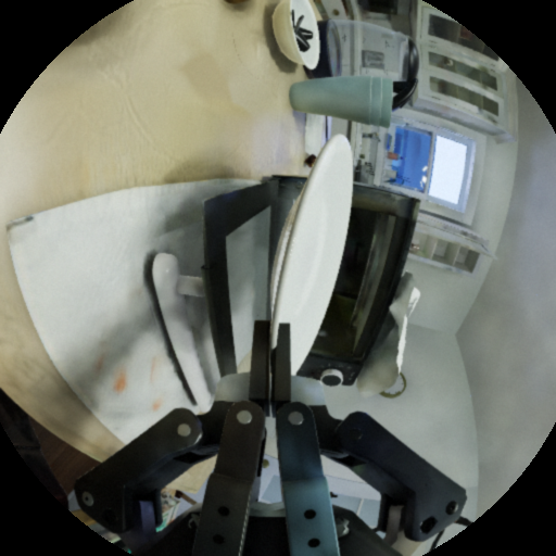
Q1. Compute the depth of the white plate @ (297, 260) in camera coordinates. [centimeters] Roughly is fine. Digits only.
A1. 13

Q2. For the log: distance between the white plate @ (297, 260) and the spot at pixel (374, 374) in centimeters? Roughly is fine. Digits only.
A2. 32

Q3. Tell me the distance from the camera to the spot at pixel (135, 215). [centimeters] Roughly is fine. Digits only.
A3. 12

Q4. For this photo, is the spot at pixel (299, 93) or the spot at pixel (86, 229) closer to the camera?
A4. spot at pixel (86, 229)

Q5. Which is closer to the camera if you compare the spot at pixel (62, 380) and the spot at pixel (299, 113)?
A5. spot at pixel (62, 380)

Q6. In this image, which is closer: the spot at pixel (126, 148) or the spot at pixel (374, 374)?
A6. spot at pixel (126, 148)

